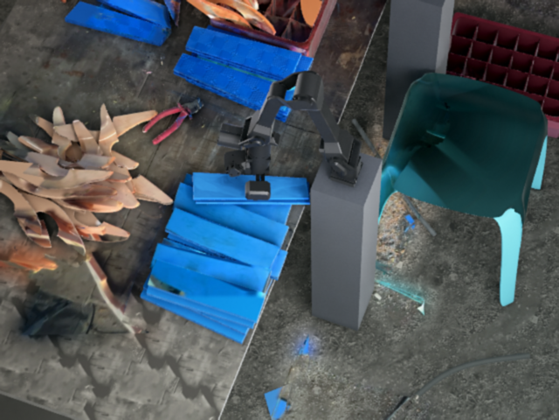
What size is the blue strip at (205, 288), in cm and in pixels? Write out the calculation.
True size ≈ 28.9 cm
Edges: (151, 271), (261, 307)
Size in the image = √((261 - 151)² + (307 - 271)²) = 116 px
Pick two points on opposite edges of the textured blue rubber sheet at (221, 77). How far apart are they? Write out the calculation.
True size ≈ 6.9 cm
Edges: (216, 91), (226, 67)
Size in the image = √((226 - 216)² + (91 - 67)²) = 26 px
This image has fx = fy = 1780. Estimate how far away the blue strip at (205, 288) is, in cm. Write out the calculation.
Distance from the camera = focal length · true size / size in the image = 1780 · 28.9 / 116 = 443.5 cm
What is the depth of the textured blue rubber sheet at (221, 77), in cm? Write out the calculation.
Distance from the camera = focal length · true size / size in the image = 1780 · 6.9 / 26 = 472.4 cm
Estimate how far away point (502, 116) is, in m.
4.814
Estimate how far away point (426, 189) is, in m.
4.727
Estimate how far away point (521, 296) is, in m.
5.120
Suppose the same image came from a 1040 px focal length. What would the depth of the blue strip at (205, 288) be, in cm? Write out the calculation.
Distance from the camera = focal length · true size / size in the image = 1040 · 28.9 / 116 = 259.1 cm
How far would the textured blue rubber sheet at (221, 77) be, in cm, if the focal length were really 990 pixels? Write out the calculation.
Distance from the camera = focal length · true size / size in the image = 990 · 6.9 / 26 = 262.7 cm
